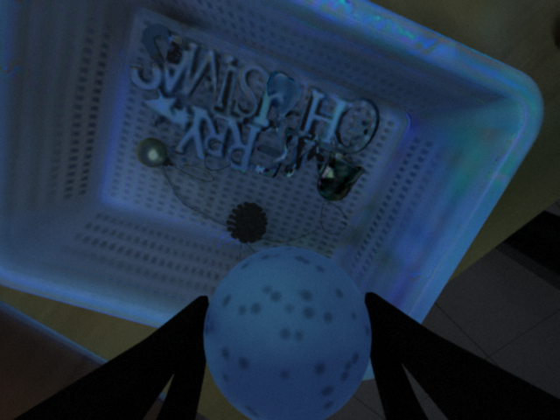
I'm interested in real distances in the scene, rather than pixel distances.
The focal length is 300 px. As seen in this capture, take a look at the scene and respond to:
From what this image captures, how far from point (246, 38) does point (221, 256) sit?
205 mm

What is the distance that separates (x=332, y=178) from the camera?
0.27 meters

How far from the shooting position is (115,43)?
250 mm

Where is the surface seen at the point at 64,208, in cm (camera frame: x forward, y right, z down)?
(27.2, -19.6, -0.1)

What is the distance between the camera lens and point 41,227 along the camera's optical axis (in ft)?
0.84

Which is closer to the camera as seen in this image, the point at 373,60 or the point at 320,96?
the point at 373,60

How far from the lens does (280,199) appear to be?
0.32 metres

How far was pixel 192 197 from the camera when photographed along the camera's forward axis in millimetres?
312

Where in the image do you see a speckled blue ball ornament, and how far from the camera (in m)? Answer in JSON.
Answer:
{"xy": [310, 351], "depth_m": 0.081}

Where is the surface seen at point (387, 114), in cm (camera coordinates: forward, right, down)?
(29.0, 10.4, -9.3)

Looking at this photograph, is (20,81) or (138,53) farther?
(138,53)

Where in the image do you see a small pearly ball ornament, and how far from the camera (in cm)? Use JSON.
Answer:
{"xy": [148, 153], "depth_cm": 26.8}

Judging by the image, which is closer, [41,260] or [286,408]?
[286,408]

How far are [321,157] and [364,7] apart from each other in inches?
5.50

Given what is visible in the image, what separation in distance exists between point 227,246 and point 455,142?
238 mm

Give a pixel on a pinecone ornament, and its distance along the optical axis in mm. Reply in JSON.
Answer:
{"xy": [244, 222], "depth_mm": 290}

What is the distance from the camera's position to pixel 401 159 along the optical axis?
0.29 meters

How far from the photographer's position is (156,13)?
0.836 feet

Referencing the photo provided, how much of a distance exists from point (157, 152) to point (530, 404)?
11.08 inches

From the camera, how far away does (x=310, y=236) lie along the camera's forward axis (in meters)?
0.33
